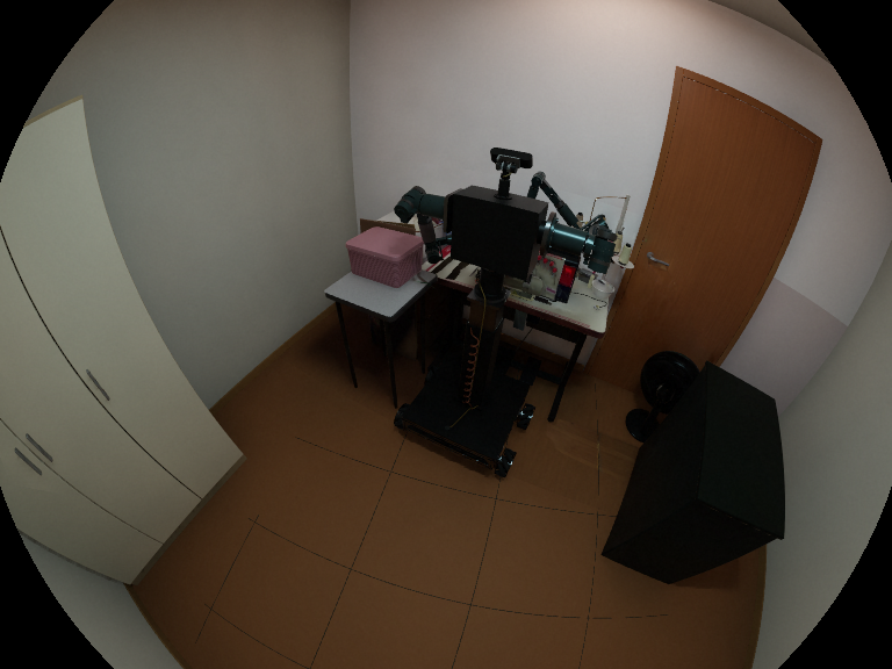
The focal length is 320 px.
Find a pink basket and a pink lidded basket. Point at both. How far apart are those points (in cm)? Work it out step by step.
Pink basket: pixel (369, 268), depth: about 164.6 cm
Pink lidded basket: pixel (375, 238), depth: about 166.6 cm
Difference across the image: about 17.2 cm
Depth difference = 166.6 - 164.6 = 2.0 cm
Total distance = sqrt(difference across the image^2 + depth difference^2) = sqrt(17.2^2 + 2.0^2) = 17.3 cm
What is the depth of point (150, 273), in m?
1.177
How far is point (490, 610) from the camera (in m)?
1.125
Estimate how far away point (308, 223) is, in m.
2.138
